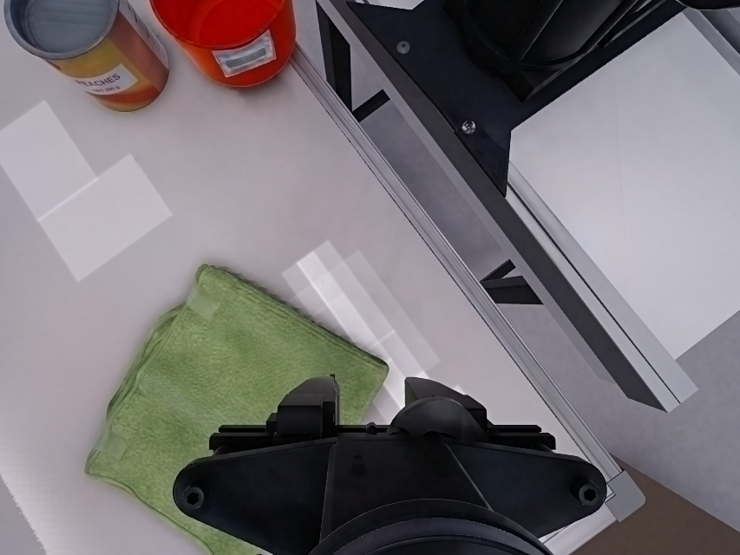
The image puts the spot at pixel (58, 280) at a depth of 23 centimeters.
The spot at pixel (85, 115) appears at a camera distance of 24 centimeters.
The camera's distance to the spot at pixel (258, 435) comes out to 10 centimeters.
The grey topped can at (118, 87) appears at a camera distance of 21 centimeters.
Measured from the camera, the spot at pixel (295, 390) is 11 centimeters away.
